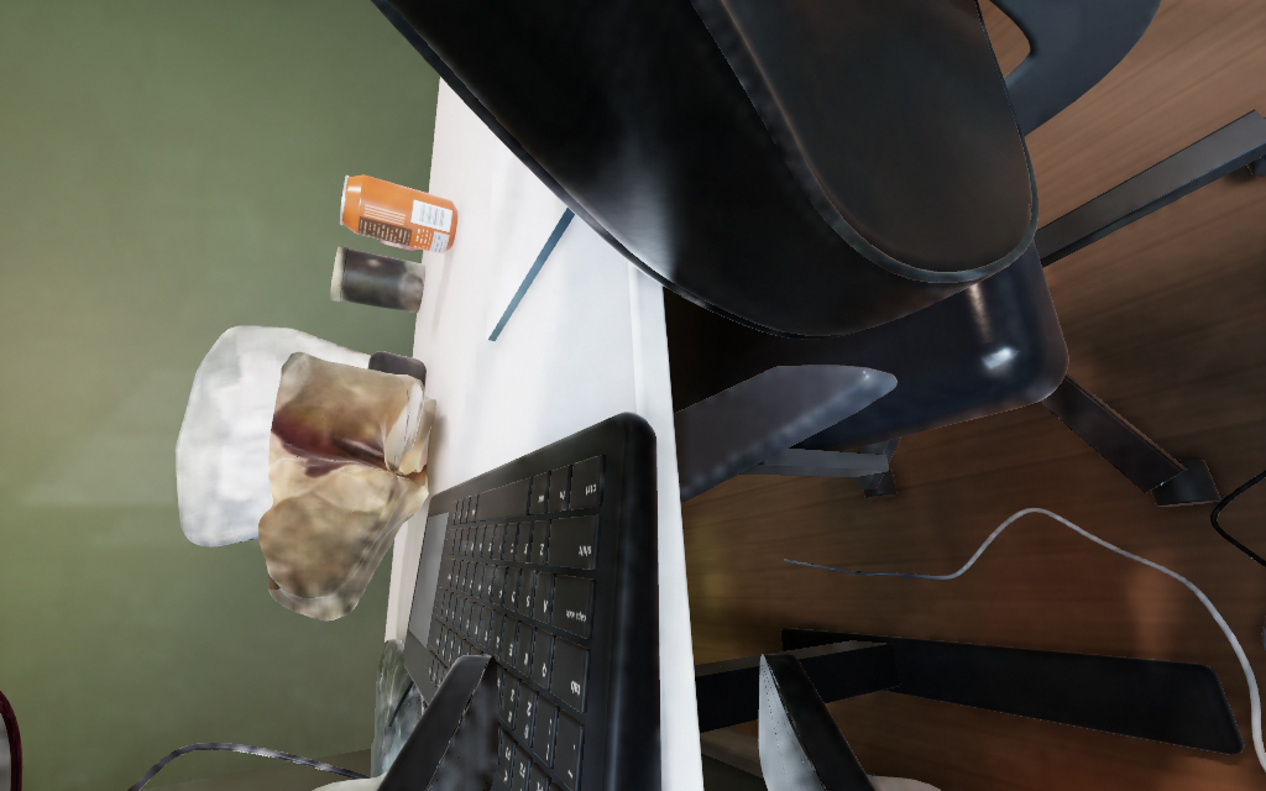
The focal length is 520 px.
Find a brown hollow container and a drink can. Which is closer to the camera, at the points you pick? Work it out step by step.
Brown hollow container: at (362, 502), depth: about 41.4 cm
Drink can: at (360, 197), depth: about 56.1 cm
Comparison: 41.4 < 56.1
Closer to the camera: brown hollow container
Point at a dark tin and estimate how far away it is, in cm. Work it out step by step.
Pixel: (349, 273)
Opposite edges: (374, 306), (382, 256)
Size in pixels = sqrt((382 - 374)^2 + (306 - 256)^2) = 51 px
Actual size: about 8.4 cm
Depth = focal length * actual size / size in pixels = 520 * 8.4 / 51 = 85.6 cm
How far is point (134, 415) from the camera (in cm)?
118.6
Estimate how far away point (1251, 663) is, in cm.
52.0
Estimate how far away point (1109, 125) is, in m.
0.680
